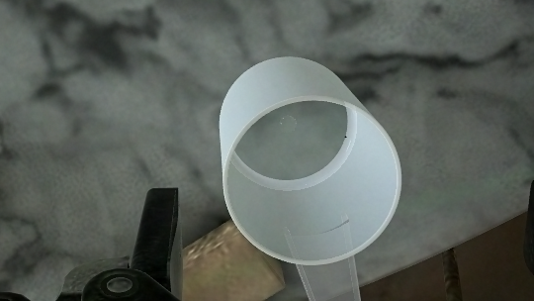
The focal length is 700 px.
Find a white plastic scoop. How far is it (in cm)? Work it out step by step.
Position in the image: (338, 193)
Endpoints: (227, 92), (374, 239)
Apparent size = √((374 − 227)² + (239 − 92)²) = 208 px
Real size ≈ 6.0 cm
Depth = focal length × real size / apparent size = 700 × 6.0 / 208 = 20.2 cm
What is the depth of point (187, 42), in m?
0.219
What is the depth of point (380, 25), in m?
0.219
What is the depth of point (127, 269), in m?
0.114
